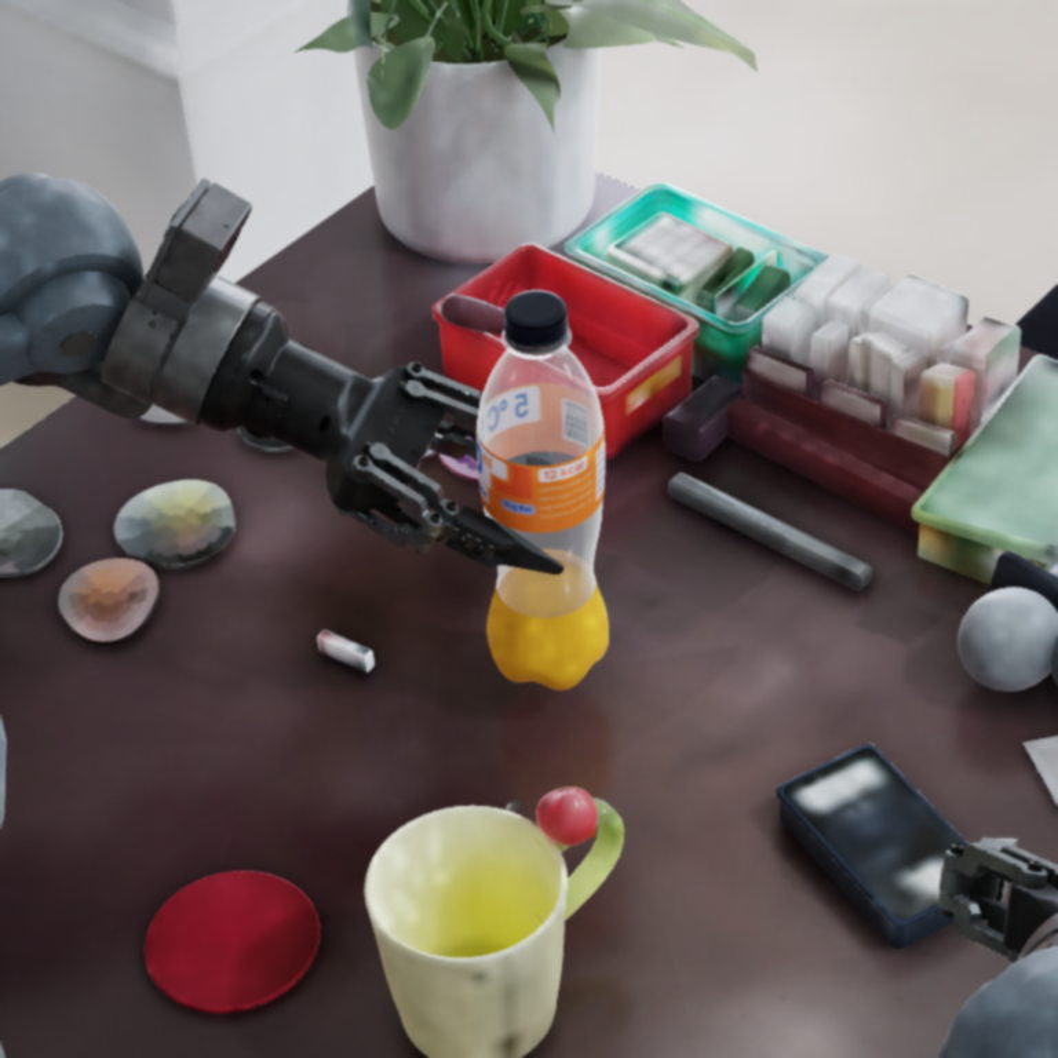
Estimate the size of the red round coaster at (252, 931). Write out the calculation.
Real span ≈ 8.9 cm
Edges: (153, 981), (311, 902)
Span in pixels = √((311 − 153)² + (981 − 902)²) = 177 px
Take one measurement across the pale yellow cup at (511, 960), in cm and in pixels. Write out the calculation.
Real span ≈ 11.9 cm
Edges: (484, 806), (528, 1052)
Span in pixels = √((528 − 484)² + (1052 − 806)²) = 250 px
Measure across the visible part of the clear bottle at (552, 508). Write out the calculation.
Real span ≈ 5.9 cm
Edges: (485, 510), (601, 507)
Span in pixels = √((601 − 485)² + (510 − 507)²) = 116 px
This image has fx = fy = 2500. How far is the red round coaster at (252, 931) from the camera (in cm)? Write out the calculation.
Distance from the camera = focal length × real span / span in pixels = 2500 × 8.9 / 177 = 125.7 cm
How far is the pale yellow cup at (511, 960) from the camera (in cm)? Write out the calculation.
Distance from the camera = focal length × real span / span in pixels = 2500 × 11.9 / 250 = 119.0 cm
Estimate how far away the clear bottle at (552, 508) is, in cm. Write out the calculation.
Distance from the camera = focal length × real span / span in pixels = 2500 × 5.9 / 116 = 127.2 cm
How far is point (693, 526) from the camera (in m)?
1.471
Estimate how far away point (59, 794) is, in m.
1.341
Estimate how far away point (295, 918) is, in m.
1.263
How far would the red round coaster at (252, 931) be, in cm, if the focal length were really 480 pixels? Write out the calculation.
Distance from the camera = focal length × real span / span in pixels = 480 × 8.9 / 177 = 24.1 cm
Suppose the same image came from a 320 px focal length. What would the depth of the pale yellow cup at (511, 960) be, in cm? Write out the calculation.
Distance from the camera = focal length × real span / span in pixels = 320 × 11.9 / 250 = 15.2 cm
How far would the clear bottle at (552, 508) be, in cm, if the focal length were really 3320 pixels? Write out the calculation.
Distance from the camera = focal length × real span / span in pixels = 3320 × 5.9 / 116 = 168.9 cm
